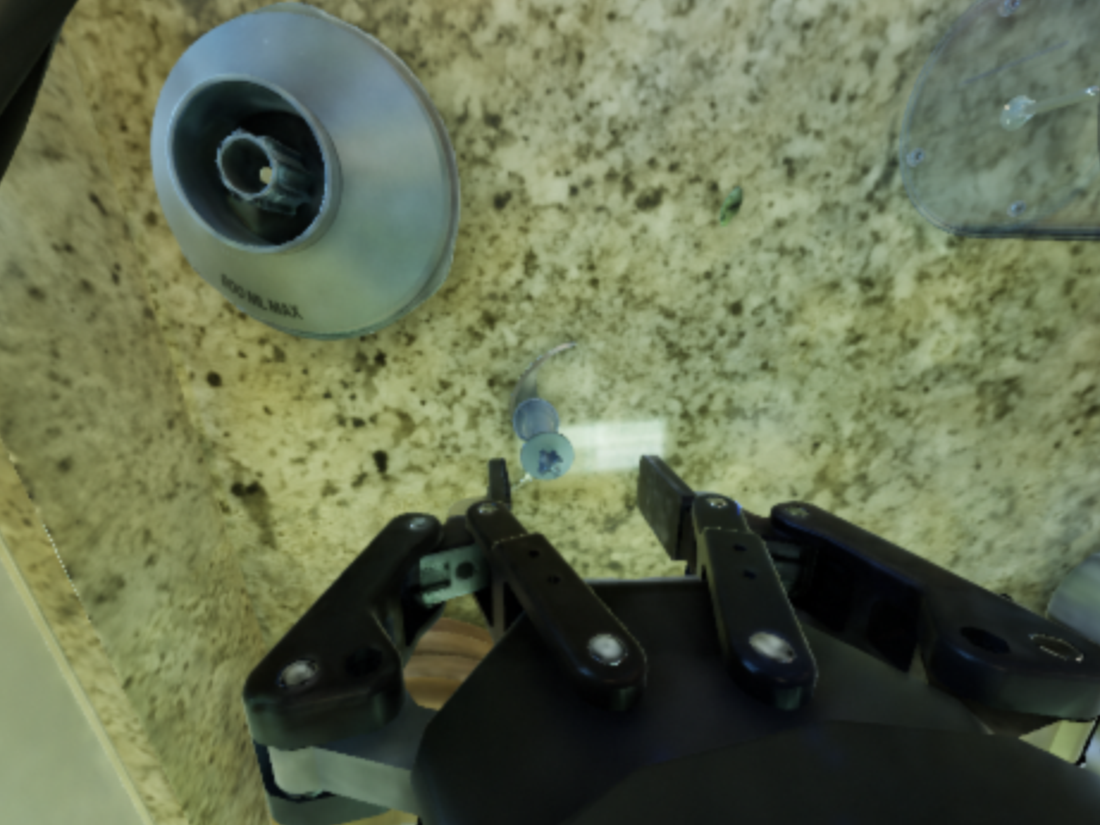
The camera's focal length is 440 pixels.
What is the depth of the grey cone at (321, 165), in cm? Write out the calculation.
Real span ≈ 12.6 cm
Endpoints: (176, 238), (436, 109)
Span in pixels = √((436 − 176)² + (238 − 109)²) = 290 px
Depth = focal length × real span ÷ span in pixels = 440 × 12.6 ÷ 290 = 19.1 cm
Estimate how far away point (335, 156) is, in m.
0.158
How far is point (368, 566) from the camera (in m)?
0.096
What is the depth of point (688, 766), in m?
0.036
